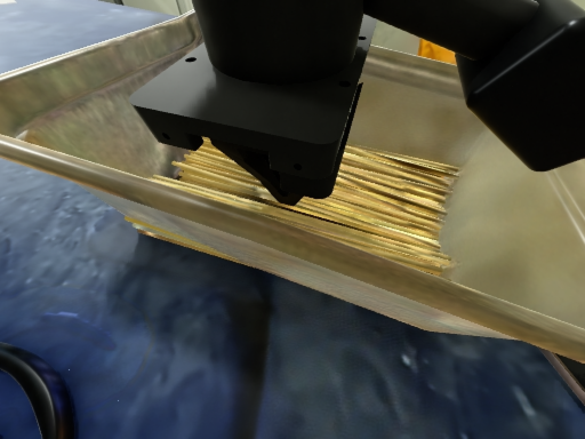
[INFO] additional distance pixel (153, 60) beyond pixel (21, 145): 3.1 inches
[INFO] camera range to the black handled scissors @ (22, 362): 4.2 inches
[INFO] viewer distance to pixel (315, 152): 2.0 inches
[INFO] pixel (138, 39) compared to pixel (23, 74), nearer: pixel (23, 74)
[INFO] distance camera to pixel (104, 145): 5.1 inches
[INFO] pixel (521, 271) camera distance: 4.1 inches
